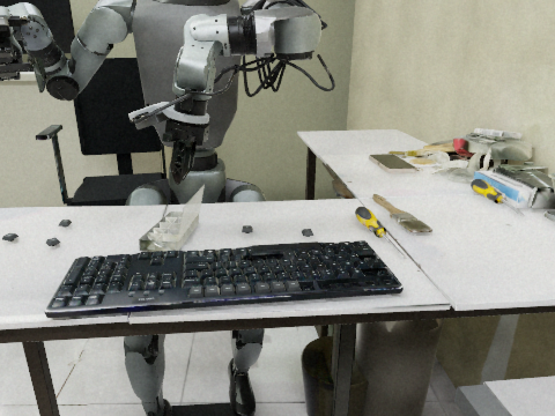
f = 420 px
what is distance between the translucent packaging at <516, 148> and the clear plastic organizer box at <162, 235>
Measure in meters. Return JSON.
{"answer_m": 0.791}
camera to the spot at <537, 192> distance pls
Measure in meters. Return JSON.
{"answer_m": 0.828}
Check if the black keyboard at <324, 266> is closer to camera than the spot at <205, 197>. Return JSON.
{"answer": true}
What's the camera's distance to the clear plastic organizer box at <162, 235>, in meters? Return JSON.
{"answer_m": 0.661}
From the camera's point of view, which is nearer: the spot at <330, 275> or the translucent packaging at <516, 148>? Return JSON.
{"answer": "spot at <330, 275>"}
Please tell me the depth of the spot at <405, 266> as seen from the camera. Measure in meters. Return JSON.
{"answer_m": 0.619}
